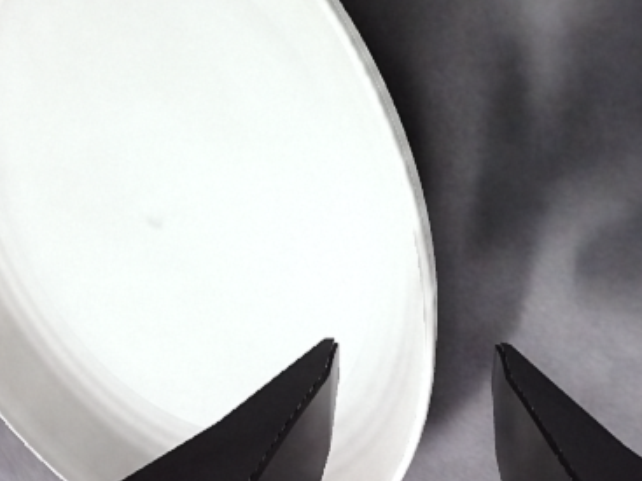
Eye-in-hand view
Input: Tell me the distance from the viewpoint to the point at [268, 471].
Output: 8.3 cm.
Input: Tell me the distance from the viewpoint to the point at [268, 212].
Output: 16.6 cm.
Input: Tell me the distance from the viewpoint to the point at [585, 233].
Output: 12.6 cm.
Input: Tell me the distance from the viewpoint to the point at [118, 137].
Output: 18.8 cm.
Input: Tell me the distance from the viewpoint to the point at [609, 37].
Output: 11.2 cm.
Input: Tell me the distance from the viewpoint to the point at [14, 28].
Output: 19.7 cm.
